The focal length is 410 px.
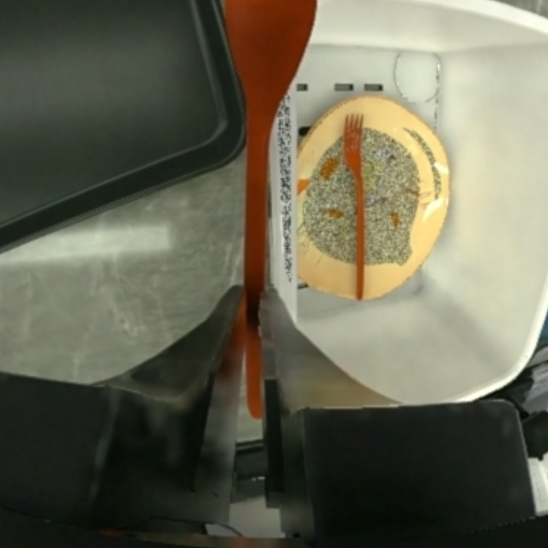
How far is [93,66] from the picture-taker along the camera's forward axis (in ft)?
0.974

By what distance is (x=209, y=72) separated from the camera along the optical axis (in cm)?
32.9

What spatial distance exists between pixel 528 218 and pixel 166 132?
1.133 feet

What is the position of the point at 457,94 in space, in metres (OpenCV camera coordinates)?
(0.192, -0.184, 0.373)

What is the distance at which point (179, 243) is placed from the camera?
0.395 meters

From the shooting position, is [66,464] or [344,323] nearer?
[66,464]

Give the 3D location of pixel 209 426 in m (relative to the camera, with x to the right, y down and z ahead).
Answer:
(-0.011, 0.027, 0.070)

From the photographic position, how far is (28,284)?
364mm

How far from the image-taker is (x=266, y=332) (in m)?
0.103

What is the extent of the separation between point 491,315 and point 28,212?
0.481 meters

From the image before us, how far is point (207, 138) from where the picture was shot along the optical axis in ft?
1.166

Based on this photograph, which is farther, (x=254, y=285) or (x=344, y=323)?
(x=344, y=323)

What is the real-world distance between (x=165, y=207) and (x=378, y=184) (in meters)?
0.211

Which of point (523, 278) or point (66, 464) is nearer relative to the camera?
point (66, 464)

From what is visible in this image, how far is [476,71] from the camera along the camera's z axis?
0.343 m

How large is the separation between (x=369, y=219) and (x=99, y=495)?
408mm

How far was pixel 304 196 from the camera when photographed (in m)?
0.377
